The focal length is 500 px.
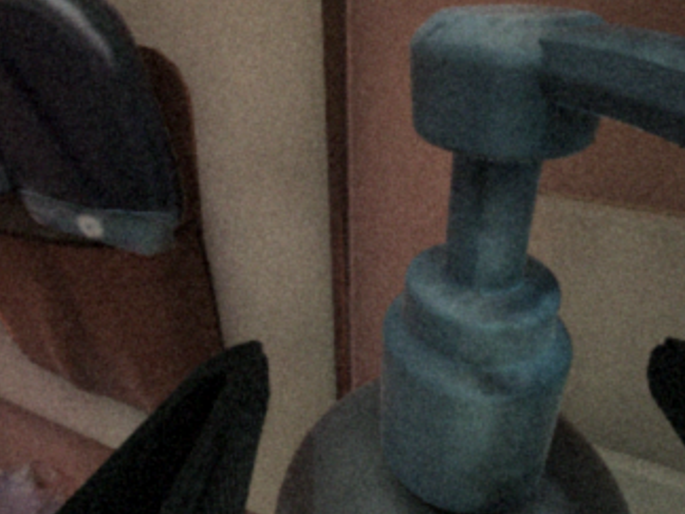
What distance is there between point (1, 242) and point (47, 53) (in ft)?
0.509

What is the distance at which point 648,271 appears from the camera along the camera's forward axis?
19.4cm

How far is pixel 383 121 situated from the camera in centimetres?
22.8

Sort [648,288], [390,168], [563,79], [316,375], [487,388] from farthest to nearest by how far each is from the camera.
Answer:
[316,375] → [390,168] → [648,288] → [487,388] → [563,79]

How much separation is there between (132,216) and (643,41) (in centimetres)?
24.3

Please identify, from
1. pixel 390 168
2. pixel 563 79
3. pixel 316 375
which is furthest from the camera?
pixel 316 375

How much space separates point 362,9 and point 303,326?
18.1cm

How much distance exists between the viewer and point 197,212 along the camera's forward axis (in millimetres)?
296

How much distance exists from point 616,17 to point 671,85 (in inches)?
6.49

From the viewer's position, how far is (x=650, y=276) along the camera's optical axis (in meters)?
0.194

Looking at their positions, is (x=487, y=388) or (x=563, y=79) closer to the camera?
(x=563, y=79)

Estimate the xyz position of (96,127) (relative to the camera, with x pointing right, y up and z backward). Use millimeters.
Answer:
(-118, 63, -244)

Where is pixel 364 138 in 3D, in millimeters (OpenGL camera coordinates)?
(11, 58, -236)

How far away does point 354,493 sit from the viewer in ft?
0.295

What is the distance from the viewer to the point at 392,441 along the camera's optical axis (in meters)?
0.082

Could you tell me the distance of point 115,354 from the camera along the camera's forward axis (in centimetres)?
37.5

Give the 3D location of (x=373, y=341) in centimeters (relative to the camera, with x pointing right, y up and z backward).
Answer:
(2.0, -5.0, -30.0)

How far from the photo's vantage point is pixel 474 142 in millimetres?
52

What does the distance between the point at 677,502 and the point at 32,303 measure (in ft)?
1.367

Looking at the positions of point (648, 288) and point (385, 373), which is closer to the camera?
point (385, 373)

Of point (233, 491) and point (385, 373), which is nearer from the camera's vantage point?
point (233, 491)

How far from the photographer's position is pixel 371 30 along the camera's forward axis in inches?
8.24

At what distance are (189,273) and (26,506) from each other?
51.2 centimetres
